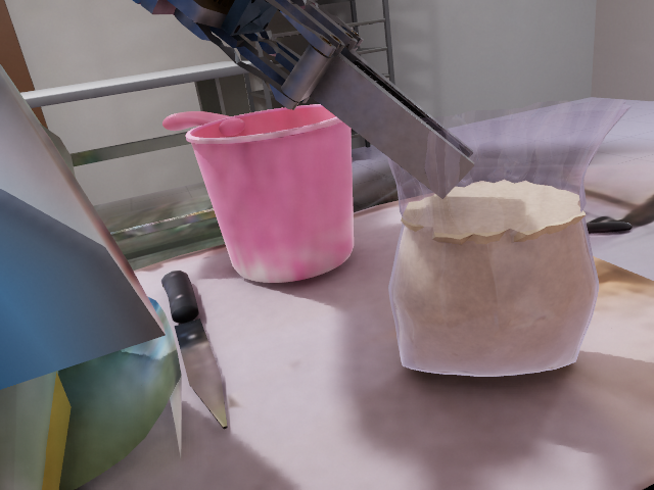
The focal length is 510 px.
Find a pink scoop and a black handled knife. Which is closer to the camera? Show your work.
Pink scoop: at (266, 192), depth ≈ 40.3 cm
Black handled knife: at (197, 370), depth ≈ 33.6 cm
Comparison: 33.6 < 40.3
Closer to the camera: black handled knife
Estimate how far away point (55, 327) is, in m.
0.11
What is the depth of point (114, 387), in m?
0.32
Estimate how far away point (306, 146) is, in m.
0.39
